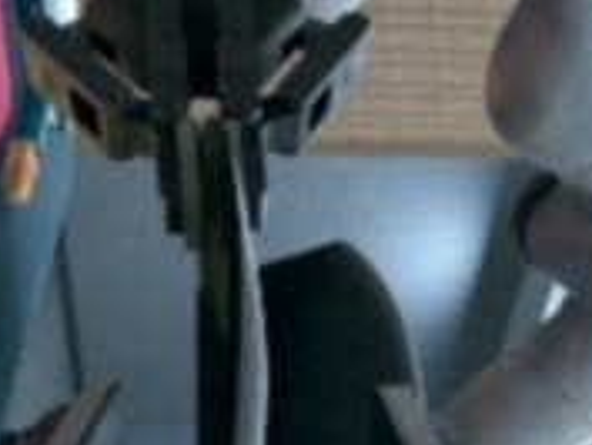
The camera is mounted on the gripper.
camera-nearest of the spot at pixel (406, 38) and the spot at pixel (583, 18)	The spot at pixel (583, 18)
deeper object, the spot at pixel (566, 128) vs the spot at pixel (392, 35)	The spot at pixel (392, 35)
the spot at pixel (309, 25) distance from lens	28.7 centimeters
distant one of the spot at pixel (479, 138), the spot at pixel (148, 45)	The spot at pixel (479, 138)
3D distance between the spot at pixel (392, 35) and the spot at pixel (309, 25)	81.3 centimeters
